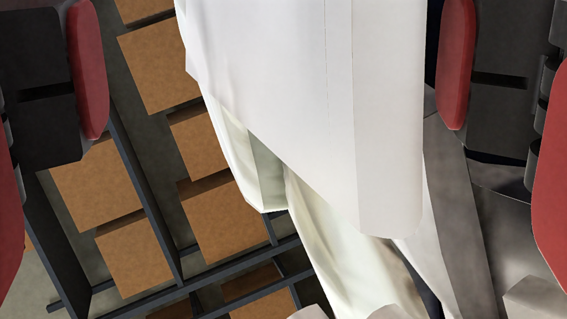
Operator: How far into the scene is the point at x=399, y=115, counting from the camera? Use cm.
Robot: 13 cm
Operator: How far into the scene is the point at x=354, y=40, counting from the camera? Use cm.
Robot: 13 cm
Operator: How far into the scene is the point at x=374, y=54, counting from the camera? Use cm.
Robot: 13 cm
Operator: How far into the scene is the point at x=242, y=0, counting from the camera? Use cm.
Robot: 22 cm
